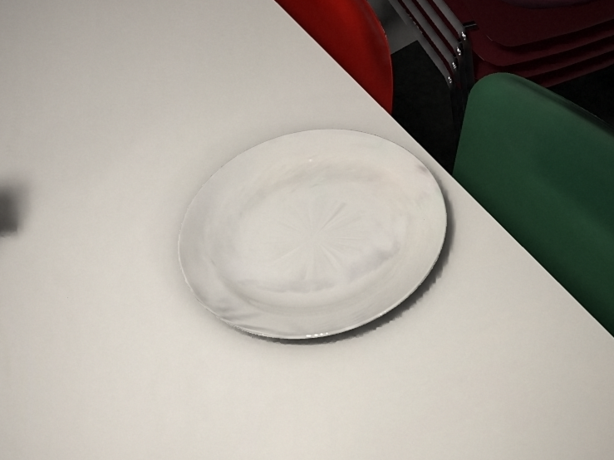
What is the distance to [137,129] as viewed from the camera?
4.504ft

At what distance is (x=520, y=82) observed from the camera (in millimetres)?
1283

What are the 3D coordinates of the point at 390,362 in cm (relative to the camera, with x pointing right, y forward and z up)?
(7.4, 112.3, -11.8)

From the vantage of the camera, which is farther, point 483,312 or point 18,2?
point 18,2

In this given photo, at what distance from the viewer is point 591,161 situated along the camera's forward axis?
1261 mm

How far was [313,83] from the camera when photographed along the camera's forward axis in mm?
1375

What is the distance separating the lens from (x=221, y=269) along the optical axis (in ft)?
3.960

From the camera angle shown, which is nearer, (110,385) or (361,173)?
(110,385)

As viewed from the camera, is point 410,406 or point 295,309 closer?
point 410,406

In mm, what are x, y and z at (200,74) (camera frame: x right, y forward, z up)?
(-120, 1415, 175)

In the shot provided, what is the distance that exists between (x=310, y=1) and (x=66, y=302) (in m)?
0.527

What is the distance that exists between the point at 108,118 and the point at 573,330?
0.575 meters

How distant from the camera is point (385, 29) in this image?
2426 millimetres

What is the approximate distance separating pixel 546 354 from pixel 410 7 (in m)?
0.861

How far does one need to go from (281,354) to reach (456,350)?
15.9 centimetres

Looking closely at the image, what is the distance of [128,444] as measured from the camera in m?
1.112

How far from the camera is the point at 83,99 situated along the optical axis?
142.0cm

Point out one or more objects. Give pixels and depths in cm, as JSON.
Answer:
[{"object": "white plate", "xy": [370, 203], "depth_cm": 123.8}]
